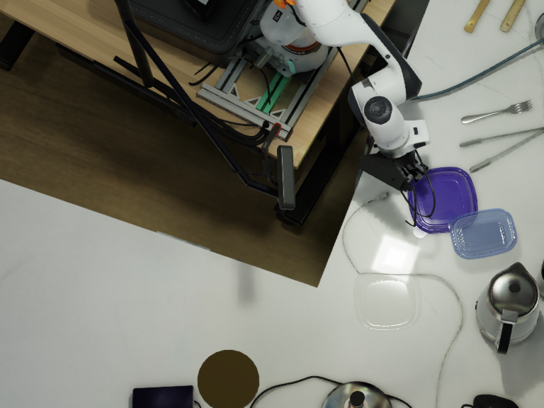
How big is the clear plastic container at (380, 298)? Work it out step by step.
True span ≈ 17.1 cm
Opposite edges: (353, 298), (421, 298)
Span in the image = 421 − 353 = 68 px
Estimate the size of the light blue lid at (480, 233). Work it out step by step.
True span ≈ 16.2 cm
Opposite edges: (451, 240), (514, 226)
Span in the image = √((514 − 451)² + (240 − 226)²) = 65 px
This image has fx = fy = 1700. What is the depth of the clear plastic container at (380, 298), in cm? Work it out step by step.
Depth = focal length × true span ÷ span in the image = 1700 × 17.1 ÷ 68 = 427.5 cm
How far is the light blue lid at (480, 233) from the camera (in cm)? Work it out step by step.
Depth = focal length × true span ÷ span in the image = 1700 × 16.2 ÷ 65 = 423.7 cm
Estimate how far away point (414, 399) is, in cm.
423.5
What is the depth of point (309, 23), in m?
3.998
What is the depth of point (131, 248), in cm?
438.4
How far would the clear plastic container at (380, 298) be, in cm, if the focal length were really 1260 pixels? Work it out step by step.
Depth = focal length × true span ÷ span in the image = 1260 × 17.1 ÷ 68 = 316.9 cm
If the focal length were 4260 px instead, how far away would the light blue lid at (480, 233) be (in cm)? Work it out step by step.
Depth = focal length × true span ÷ span in the image = 4260 × 16.2 ÷ 65 = 1061.7 cm
